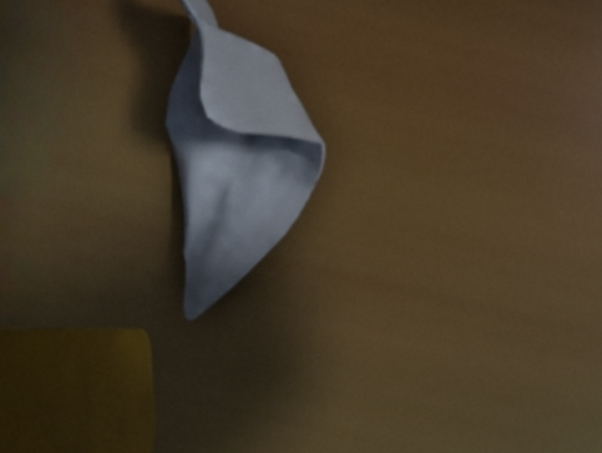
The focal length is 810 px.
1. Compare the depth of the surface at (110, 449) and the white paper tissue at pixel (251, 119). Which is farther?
The white paper tissue at pixel (251, 119) is farther.
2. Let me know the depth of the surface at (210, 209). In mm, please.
192 mm or so.
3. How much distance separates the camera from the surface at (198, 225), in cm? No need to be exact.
Around 19 cm.
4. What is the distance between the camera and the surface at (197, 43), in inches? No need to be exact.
It's about 7 in away.
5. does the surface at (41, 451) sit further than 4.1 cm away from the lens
yes
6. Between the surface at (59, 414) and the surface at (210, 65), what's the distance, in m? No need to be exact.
Close to 0.10 m.
